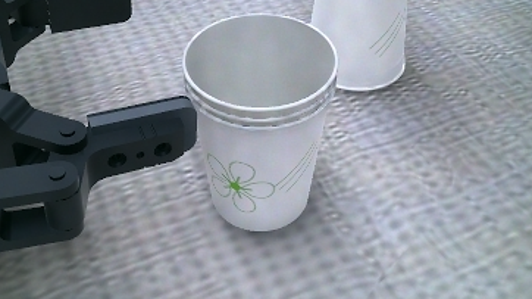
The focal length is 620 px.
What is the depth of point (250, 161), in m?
0.280
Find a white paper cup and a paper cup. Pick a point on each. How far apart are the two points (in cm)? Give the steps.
White paper cup: pixel (279, 156), depth ≈ 27.9 cm
Paper cup: pixel (281, 84), depth ≈ 32.6 cm
Offset across the image ≈ 3.3 cm
Depth offset = 32.6 − 27.9 = 4.7 cm
Straight-line distance = √(offset across the image² + depth offset²) = √(3.3² + 4.7²) = 5.7 cm
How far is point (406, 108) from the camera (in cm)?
39.4
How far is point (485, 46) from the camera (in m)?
0.443
